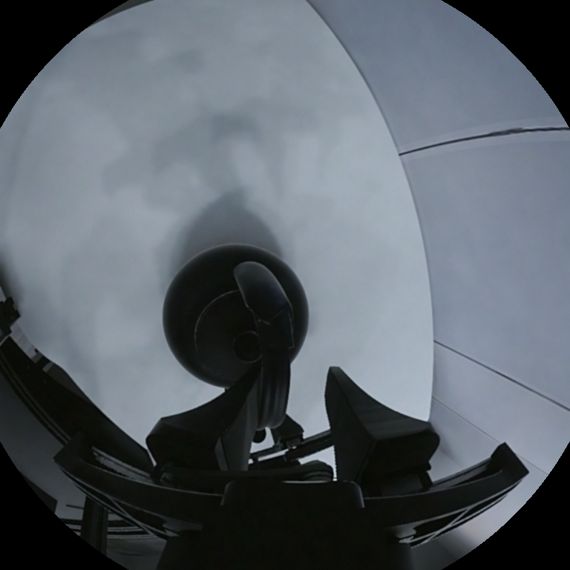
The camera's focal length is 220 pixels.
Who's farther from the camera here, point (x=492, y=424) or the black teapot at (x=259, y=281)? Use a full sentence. Seen from the camera, of point (x=492, y=424) and the black teapot at (x=259, y=281) the further one is point (x=492, y=424).
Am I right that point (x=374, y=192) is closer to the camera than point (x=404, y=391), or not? Yes.
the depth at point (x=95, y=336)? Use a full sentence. The distance between the lens and point (x=95, y=336) is 18.8cm.
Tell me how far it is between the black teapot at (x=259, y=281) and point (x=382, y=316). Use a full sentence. As the crow flies, the black teapot at (x=259, y=281) to point (x=382, y=316) is 27.7cm.
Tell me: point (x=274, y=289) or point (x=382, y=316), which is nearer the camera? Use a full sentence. Out of point (x=274, y=289) and point (x=382, y=316), closest to the camera is point (x=274, y=289).
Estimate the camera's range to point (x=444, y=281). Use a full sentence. Looking through the camera, point (x=444, y=281) is about 33.6cm away.
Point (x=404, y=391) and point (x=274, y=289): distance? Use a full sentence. In the real scene, point (x=404, y=391) and point (x=274, y=289) are separated by 48.3cm, point to point.
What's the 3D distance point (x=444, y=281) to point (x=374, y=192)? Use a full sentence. The distance separating point (x=444, y=281) and point (x=374, y=192) is roughly 21.4cm.
